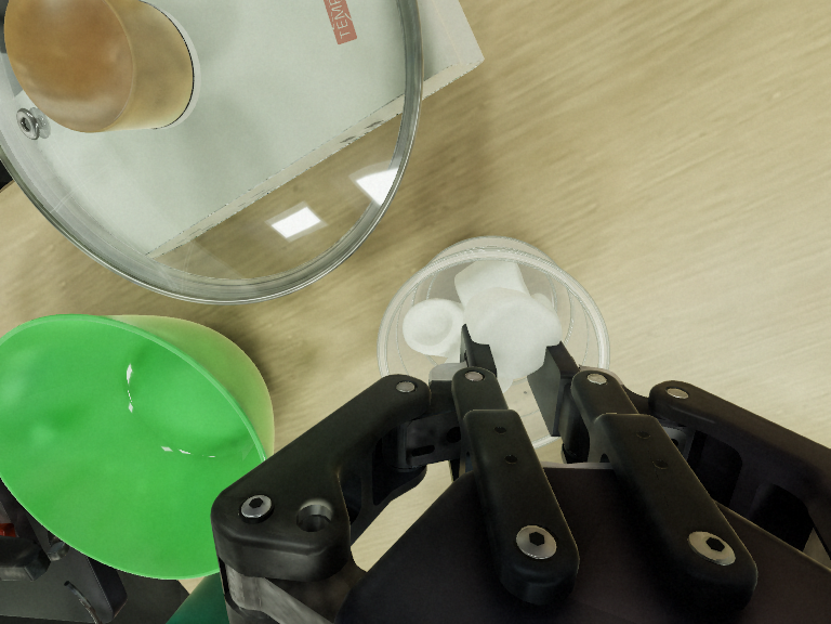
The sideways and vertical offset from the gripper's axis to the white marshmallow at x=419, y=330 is 3.1 centimetres left and 1.5 centimetres down.
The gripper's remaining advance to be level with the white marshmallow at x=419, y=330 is 4.9 centimetres.
